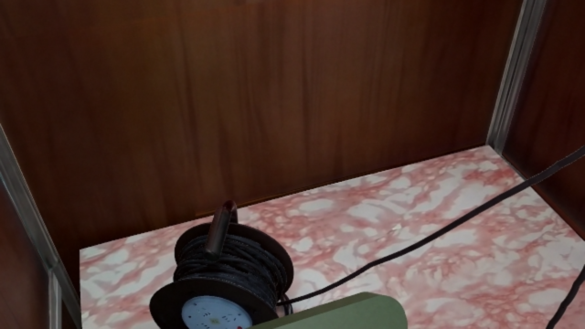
[INFO] distant one of the black cable near column 406, row 250, the spot at column 380, row 4: the spot at column 380, row 4
[INFO] depth at the spot at column 69, row 126: 44.0 inches
[INFO] the spot at column 219, row 201 vs the spot at column 180, row 307 nearer: the spot at column 180, row 307
[INFO] the spot at column 180, row 307 / the black cable near column 406, row 250 distance: 16.3 inches
[INFO] range to the spot at column 249, row 291: 34.6 inches
[INFO] the spot at column 483, row 56 z-depth: 54.3 inches
[INFO] point-to-point distance the spot at column 219, row 201–the spot at column 55, row 151: 16.1 inches
[INFO] the spot at column 55, row 151 z distance from camera: 45.0 inches
